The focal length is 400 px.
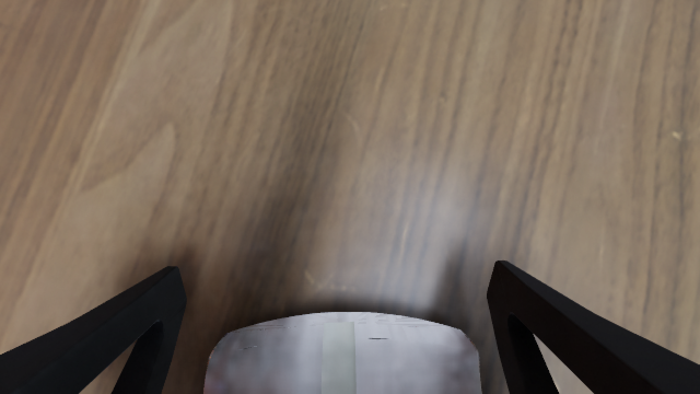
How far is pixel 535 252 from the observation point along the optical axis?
14.0 cm

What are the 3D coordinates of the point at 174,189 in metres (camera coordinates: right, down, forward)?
(-0.063, -0.003, 0.141)

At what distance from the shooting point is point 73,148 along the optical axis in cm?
14.3

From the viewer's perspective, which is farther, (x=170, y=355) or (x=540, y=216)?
(x=540, y=216)

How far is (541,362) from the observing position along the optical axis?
97mm

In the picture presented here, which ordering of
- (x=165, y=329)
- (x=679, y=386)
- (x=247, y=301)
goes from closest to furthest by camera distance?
1. (x=679, y=386)
2. (x=165, y=329)
3. (x=247, y=301)

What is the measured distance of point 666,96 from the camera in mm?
149

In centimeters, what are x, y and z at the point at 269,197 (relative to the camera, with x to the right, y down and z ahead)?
(-2.9, 0.0, 14.1)

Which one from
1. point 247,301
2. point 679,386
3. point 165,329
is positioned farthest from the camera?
point 247,301

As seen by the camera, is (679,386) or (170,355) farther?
(170,355)

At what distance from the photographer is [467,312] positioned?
0.136 meters

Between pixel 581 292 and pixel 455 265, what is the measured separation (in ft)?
0.146

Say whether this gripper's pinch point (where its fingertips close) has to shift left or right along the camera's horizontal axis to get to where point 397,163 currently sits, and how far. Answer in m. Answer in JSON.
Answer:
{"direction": "right", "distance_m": 0.021}

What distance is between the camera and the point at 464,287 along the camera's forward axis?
0.137m

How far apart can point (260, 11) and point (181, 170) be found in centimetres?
6.8

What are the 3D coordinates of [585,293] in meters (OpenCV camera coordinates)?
(0.082, 0.034, 0.138)

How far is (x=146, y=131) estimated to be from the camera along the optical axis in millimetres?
144

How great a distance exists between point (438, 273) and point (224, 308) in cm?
7.4

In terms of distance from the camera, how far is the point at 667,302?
13.8 cm

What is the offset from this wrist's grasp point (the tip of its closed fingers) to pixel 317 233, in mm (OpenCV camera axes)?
(-8, -11, 25)

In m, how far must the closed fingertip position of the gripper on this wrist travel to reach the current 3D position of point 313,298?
0.026

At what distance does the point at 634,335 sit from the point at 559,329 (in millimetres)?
13

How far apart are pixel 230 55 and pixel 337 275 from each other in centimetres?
9.1

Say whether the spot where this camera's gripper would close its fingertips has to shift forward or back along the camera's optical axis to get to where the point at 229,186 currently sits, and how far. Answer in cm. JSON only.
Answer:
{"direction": "forward", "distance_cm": 2.7}

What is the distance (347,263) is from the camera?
0.138 metres

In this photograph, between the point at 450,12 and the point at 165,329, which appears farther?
the point at 450,12

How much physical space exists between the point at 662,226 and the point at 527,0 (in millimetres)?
98
